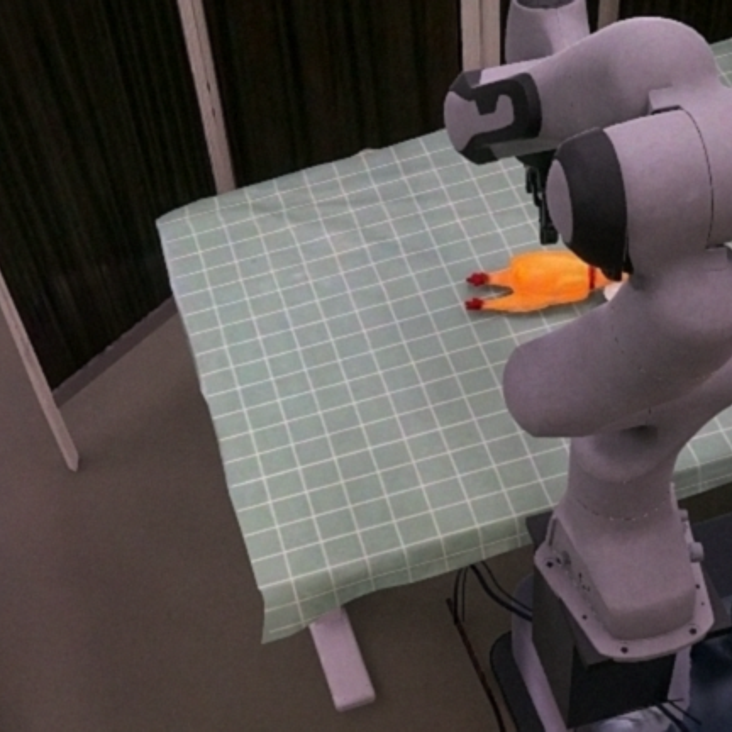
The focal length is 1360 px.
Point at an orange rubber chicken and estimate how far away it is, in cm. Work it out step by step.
Location: (539, 285)
Opposite edges: (538, 252), (549, 304)
Size in pixels = sqrt((549 - 538)^2 + (304 - 252)^2) = 53 px
Actual size: about 7.2 cm
Distance = focal length * actual size / size in pixels = 1360 * 7.2 / 53 = 184.8 cm
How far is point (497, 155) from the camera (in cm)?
143.5
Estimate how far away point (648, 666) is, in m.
1.744
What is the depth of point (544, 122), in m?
1.246
